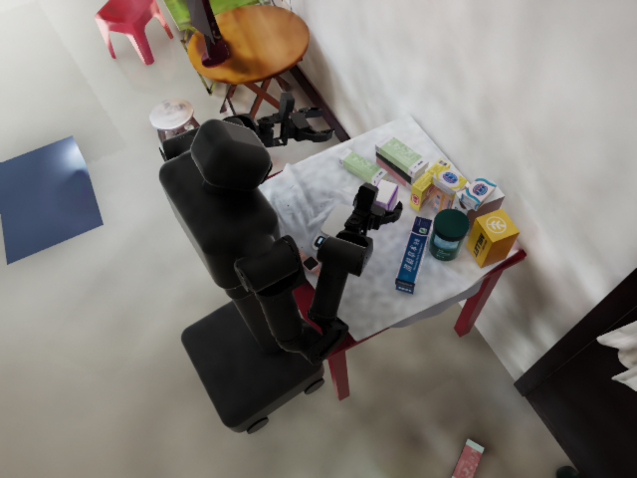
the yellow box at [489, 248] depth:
1.4 m
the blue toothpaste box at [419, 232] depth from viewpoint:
1.5 m
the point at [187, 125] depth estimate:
2.9 m
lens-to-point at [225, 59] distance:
2.4 m
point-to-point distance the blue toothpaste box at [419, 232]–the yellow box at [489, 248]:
0.2 m
